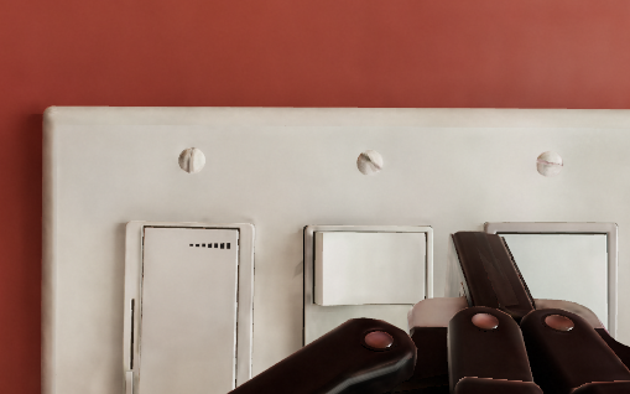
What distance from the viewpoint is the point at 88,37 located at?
20.5cm

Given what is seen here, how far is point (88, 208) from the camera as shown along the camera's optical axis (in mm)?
198

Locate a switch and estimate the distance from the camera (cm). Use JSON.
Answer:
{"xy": [381, 262], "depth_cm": 19.3}

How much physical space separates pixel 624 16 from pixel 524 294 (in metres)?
0.098

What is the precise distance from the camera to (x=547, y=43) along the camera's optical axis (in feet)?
0.660

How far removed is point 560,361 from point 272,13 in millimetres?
125

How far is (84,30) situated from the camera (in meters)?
0.206

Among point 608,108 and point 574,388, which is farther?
point 608,108

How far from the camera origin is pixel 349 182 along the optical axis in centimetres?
19.5

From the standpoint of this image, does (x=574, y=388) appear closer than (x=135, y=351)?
Yes

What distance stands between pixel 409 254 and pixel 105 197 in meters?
0.079

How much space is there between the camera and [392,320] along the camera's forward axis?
19.3 centimetres

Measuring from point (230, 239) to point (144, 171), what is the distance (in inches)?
1.13

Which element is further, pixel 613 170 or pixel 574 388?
pixel 613 170

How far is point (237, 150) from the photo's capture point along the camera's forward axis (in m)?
0.197

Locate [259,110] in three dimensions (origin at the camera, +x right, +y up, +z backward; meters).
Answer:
(-0.014, 0.022, -0.198)

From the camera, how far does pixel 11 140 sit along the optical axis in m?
0.206

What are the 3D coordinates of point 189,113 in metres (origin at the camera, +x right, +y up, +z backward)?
(-0.032, 0.022, -0.198)
